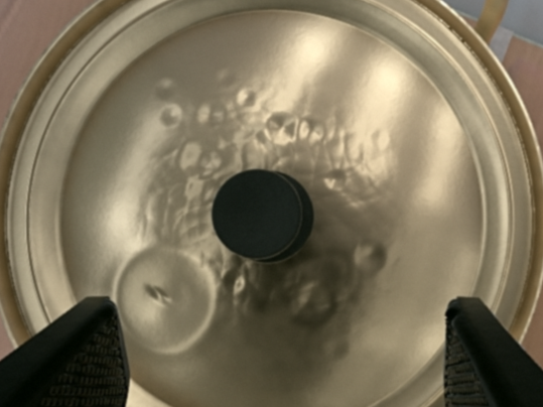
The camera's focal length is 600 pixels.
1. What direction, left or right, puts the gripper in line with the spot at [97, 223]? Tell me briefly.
That's left.
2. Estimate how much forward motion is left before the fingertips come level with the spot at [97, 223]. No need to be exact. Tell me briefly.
Around 7 centimetres forward.
